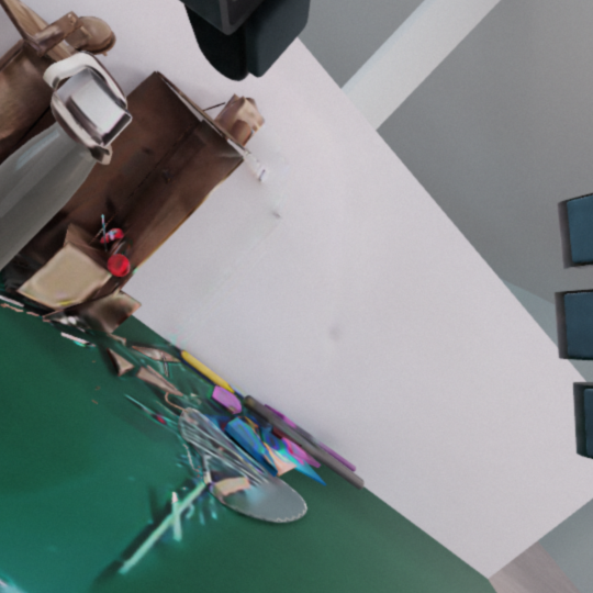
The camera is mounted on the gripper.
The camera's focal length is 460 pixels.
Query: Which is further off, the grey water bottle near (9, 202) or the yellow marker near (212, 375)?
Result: the yellow marker
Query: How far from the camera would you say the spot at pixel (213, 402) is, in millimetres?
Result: 666mm
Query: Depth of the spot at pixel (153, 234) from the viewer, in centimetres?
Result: 54.6cm
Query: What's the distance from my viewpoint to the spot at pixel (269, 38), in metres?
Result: 0.102m
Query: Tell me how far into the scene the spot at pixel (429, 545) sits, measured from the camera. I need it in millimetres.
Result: 904mm
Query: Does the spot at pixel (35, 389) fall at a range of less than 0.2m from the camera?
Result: no
